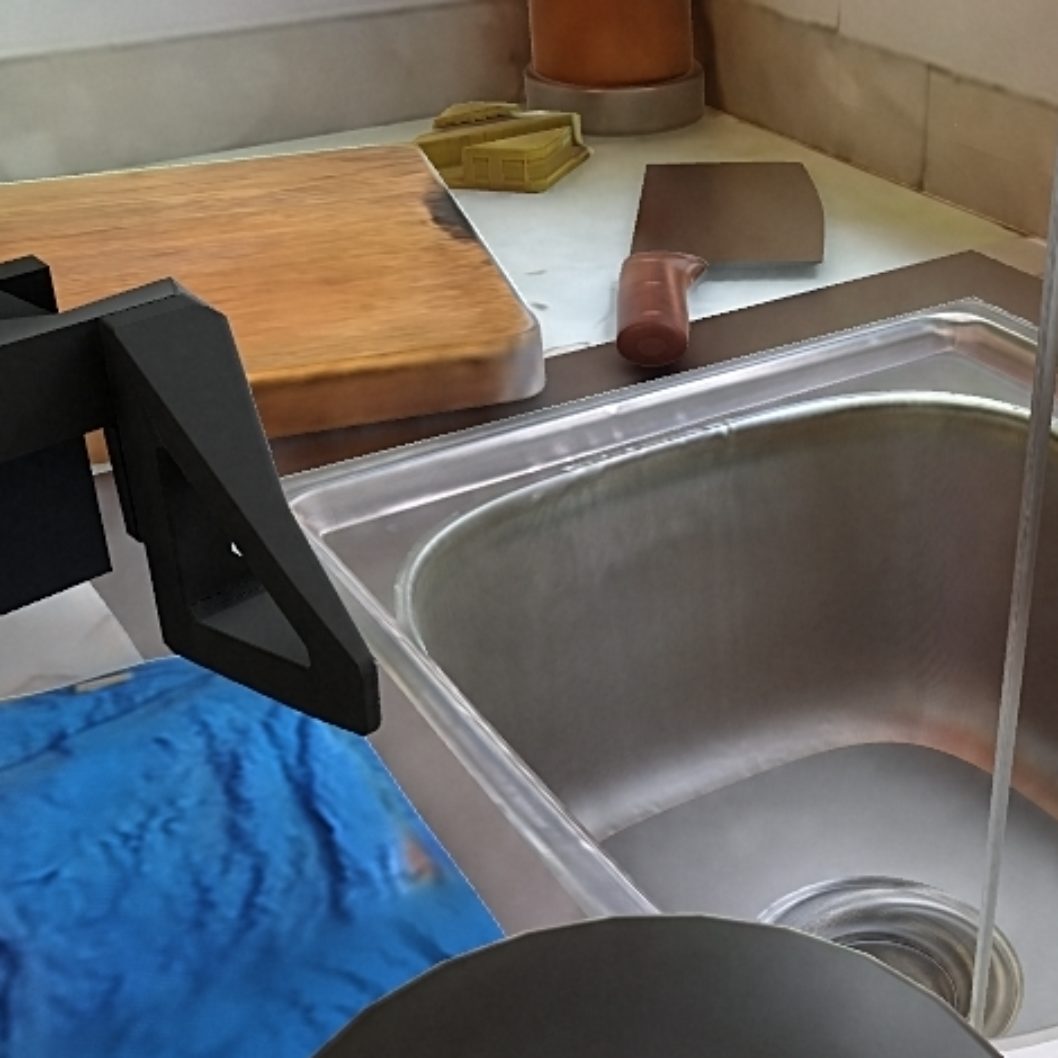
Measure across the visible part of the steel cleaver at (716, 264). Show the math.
Real size ≈ 9.4 cm
Edges: (621, 264), (816, 264)
Size in the image = 816 − 621 = 195 px
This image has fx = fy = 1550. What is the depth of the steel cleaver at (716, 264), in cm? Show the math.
Depth = focal length × real size / size in the image = 1550 × 9.4 / 195 = 74.7 cm
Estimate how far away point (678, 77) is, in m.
0.97
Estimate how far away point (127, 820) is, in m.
0.41
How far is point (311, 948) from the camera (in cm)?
36.9
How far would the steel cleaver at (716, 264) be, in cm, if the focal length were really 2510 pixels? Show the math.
Depth = focal length × real size / size in the image = 2510 × 9.4 / 195 = 121.0 cm
